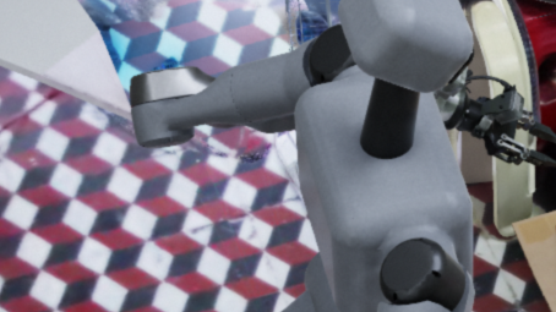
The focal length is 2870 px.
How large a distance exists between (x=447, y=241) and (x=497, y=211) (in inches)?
57.58

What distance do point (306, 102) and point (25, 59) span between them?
4.807ft

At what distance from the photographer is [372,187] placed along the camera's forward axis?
388.7 centimetres

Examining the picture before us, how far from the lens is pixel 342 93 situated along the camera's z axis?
400.7 centimetres

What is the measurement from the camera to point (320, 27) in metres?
5.210

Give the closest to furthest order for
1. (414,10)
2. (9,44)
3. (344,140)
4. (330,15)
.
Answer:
(414,10)
(344,140)
(330,15)
(9,44)

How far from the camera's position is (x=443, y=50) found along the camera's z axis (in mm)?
3734

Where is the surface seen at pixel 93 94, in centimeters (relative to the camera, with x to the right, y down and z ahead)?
(-34.1, -11.3, 531.0)

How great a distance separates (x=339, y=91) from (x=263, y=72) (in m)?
0.201

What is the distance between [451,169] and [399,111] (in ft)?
0.388

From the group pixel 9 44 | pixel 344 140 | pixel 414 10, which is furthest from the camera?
pixel 9 44

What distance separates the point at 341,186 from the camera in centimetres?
389.6

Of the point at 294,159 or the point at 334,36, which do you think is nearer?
the point at 334,36

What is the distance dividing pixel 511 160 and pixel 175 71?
550mm

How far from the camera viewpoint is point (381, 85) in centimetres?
384.2

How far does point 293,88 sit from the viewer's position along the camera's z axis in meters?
4.142

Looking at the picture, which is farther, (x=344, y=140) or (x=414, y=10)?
(x=344, y=140)

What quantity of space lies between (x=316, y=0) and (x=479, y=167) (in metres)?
0.513

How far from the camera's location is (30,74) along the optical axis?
537.0cm

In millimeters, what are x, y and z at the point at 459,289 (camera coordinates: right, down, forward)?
(243, 178, 3827)

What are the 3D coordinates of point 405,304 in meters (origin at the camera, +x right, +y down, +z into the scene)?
(0.170, 0.196, 3.802)

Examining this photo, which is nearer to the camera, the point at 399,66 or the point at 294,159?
the point at 399,66

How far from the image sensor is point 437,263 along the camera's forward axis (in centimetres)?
379.6
